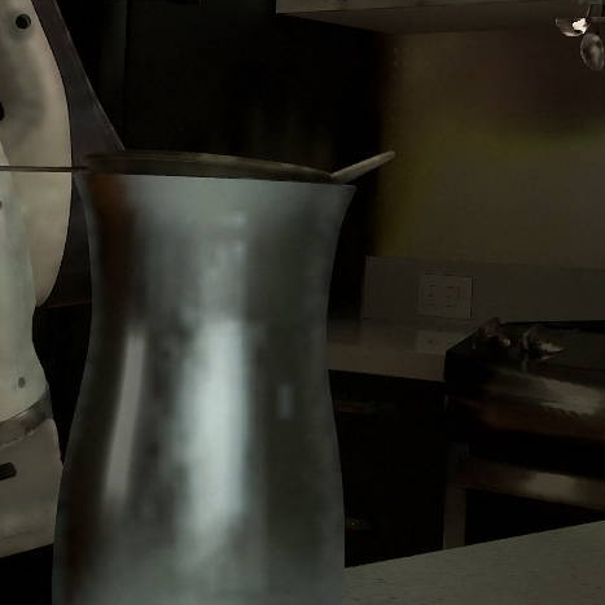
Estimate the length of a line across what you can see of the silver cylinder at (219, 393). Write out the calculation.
True span ~ 7.0 cm
Opposite edges: (80, 389), (331, 397)
Span in the image = sqrt((331 - 80)**2 + (397 - 389)**2) = 251 px
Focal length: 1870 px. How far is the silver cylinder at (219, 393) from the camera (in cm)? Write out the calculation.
Depth = focal length * true span / span in the image = 1870 * 7.0 / 251 = 52.2 cm
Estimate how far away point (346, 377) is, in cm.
253.6
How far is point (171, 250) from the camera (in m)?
0.50
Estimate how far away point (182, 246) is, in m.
0.50
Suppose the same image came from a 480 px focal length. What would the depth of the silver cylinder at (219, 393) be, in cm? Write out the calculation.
Depth = focal length * true span / span in the image = 480 * 7.0 / 251 = 13.4 cm
